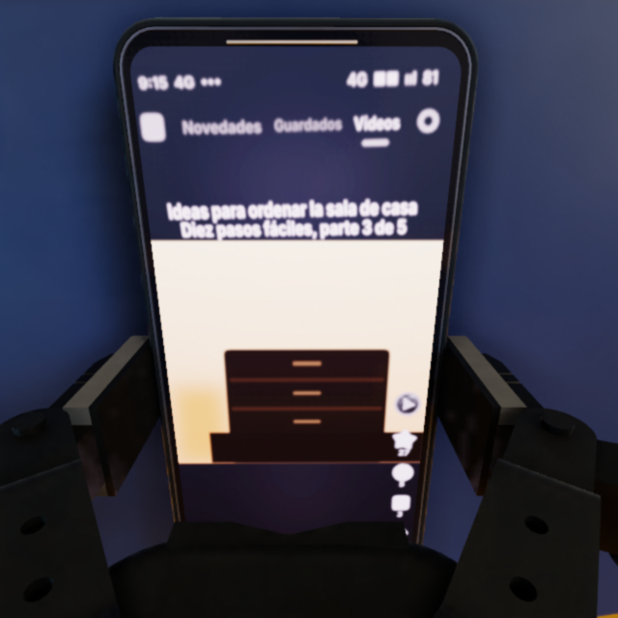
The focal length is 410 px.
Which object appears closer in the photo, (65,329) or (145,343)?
(145,343)

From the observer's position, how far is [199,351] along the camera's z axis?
0.105m

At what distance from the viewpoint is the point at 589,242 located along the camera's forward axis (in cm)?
11.7

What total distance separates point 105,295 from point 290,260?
6.2cm

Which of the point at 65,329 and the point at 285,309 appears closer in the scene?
the point at 285,309

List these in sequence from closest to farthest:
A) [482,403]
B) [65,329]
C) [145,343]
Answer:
[482,403] → [145,343] → [65,329]

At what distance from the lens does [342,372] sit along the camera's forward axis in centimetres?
10.7

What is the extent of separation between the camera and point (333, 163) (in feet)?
0.298

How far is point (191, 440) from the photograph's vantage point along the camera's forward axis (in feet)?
0.374

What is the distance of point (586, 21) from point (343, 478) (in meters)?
0.132

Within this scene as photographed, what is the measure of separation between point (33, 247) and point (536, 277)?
14.6 centimetres

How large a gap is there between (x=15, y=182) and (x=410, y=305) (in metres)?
0.110

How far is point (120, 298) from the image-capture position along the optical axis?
123mm

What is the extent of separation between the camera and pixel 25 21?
0.323ft

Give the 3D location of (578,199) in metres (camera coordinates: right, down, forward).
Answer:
(0.074, -0.030, 0.113)

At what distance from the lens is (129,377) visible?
0.309 feet

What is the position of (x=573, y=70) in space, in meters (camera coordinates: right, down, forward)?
(0.065, -0.059, 0.102)
